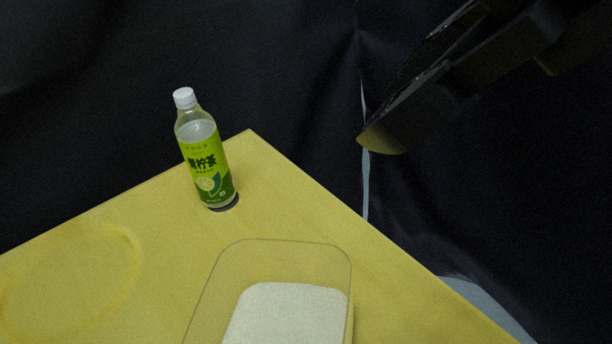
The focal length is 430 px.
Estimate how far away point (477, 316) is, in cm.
55.2
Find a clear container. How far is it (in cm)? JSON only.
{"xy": [216, 294], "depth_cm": 52.0}
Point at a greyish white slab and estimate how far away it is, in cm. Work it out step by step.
Position in the image: (310, 295)
Edges: (294, 294), (323, 298)
Size in the image = sqrt((323 - 294)^2 + (298 - 294)^2) = 29 px
Actual size: about 3.8 cm
Distance from the camera = focal length * actual size / size in the image = 430 * 3.8 / 29 = 56.3 cm
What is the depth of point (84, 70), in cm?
83.7
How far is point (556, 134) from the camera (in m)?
0.840
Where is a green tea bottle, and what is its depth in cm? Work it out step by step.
Position in the image: (198, 154)
Edges: (185, 162), (224, 149)
Size in the image = sqrt((224 - 185)^2 + (162 - 149)^2) = 41 px
Actual size: about 6.3 cm
Distance from the camera = focal length * actual size / size in the image = 430 * 6.3 / 41 = 66.1 cm
